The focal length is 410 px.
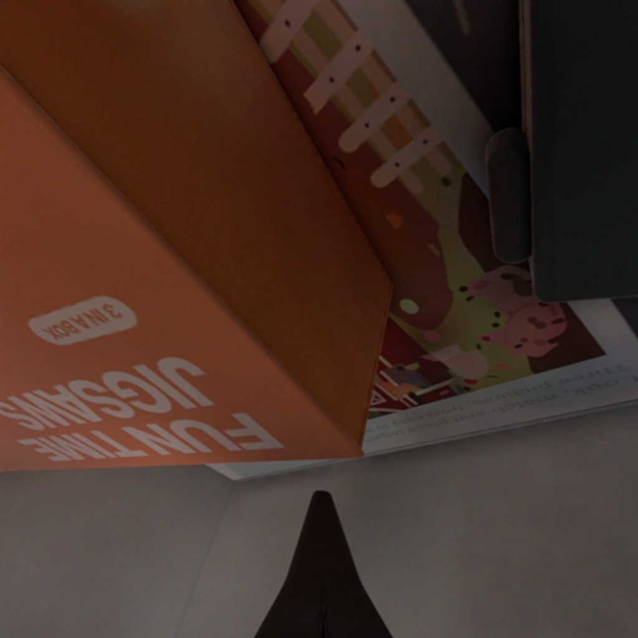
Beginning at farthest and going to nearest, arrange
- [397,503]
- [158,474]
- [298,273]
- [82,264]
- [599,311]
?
[158,474] → [397,503] → [599,311] → [298,273] → [82,264]

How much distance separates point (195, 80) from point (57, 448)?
0.127 metres

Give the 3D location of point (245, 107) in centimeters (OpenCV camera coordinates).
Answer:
(-1.4, -4.1, 8.0)

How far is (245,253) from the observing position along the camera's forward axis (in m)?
0.071

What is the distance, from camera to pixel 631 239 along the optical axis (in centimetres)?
7.4

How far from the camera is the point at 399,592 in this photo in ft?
0.540

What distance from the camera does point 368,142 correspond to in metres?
0.098

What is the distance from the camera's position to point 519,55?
79 mm

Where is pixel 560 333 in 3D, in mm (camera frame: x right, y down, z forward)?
(75, 4, 127)

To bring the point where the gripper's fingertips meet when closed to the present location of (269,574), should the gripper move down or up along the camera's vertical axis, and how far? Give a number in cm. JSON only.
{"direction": "down", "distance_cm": 8.7}

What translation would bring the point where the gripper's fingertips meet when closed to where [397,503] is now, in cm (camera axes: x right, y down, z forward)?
(3.6, 3.3, 7.3)

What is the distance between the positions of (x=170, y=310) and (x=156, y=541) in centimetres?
26.0

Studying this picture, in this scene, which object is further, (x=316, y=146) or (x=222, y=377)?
(x=316, y=146)

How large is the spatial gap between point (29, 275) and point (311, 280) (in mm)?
50

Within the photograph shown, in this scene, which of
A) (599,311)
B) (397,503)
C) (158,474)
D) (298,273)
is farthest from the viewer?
(158,474)

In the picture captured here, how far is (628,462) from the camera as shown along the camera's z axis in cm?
13.5

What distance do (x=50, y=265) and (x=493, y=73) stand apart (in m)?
0.089

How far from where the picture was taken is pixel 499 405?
0.160 meters

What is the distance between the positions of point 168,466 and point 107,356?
0.236m

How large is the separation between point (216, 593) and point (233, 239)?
25.9 cm

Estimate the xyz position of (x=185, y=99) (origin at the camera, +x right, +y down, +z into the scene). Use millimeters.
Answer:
(-22, -36, 66)

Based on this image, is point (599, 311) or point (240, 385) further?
point (599, 311)

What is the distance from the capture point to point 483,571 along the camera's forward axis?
147 millimetres

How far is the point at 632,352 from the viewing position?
0.125 metres

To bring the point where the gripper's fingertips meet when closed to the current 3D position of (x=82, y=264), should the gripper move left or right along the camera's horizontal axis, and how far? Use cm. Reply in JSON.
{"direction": "left", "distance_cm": 3.7}

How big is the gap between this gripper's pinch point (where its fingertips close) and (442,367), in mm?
67

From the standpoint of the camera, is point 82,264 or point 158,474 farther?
point 158,474
